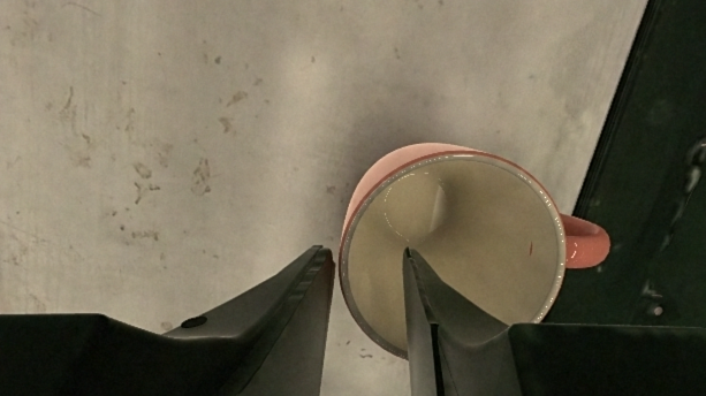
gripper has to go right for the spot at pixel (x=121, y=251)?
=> No.
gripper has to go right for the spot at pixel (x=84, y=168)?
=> No.
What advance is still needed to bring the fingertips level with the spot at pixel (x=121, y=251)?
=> 45 millimeters.
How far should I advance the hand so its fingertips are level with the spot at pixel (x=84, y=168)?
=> 75 millimeters.
